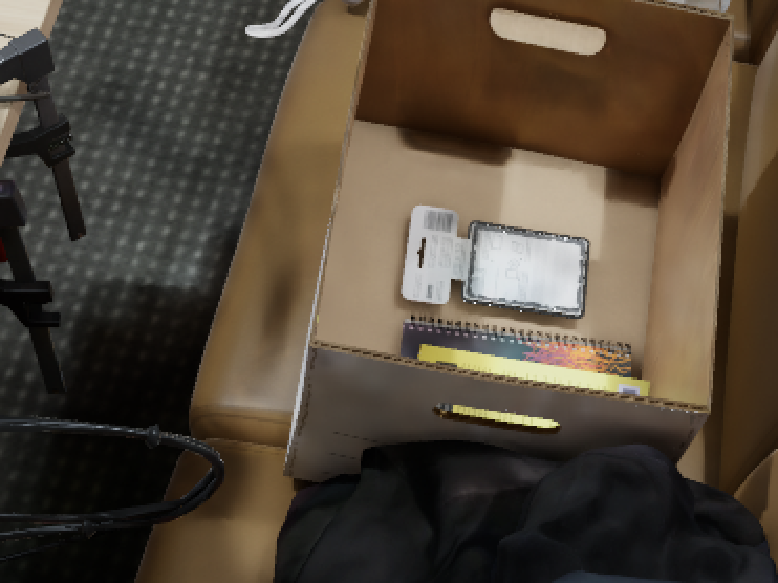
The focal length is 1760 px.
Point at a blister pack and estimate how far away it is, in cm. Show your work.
Position in the image: (542, 267)
Opposite edges: (406, 251), (586, 275)
Size in pixels = √((586 − 406)² + (275 − 251)²) = 182 px
Physical size ≈ 17.1 cm
Depth = focal length × physical size / size in pixels = 1760 × 17.1 / 182 = 165.4 cm
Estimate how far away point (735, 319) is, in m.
1.704
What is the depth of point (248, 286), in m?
1.691
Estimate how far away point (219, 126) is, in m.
2.417
